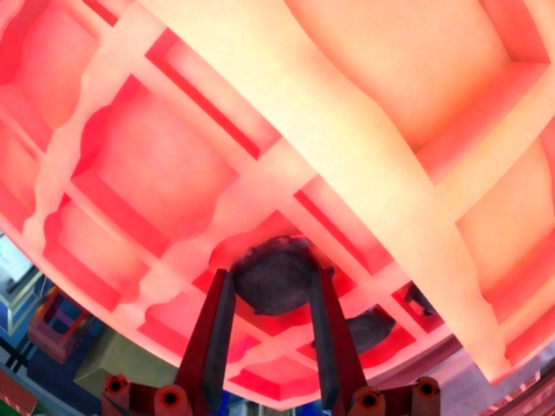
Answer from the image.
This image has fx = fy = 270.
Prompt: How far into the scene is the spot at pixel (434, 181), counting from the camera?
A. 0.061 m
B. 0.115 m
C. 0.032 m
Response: A.

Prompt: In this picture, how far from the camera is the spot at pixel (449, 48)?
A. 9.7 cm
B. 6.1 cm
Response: B.

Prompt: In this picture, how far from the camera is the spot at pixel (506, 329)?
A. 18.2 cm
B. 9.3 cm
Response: B.

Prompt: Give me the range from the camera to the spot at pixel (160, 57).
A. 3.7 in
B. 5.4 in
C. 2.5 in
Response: A.

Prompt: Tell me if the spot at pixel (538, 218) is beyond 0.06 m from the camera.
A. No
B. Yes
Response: B.

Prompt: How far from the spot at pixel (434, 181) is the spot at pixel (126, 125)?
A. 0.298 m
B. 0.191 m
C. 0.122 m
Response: C.

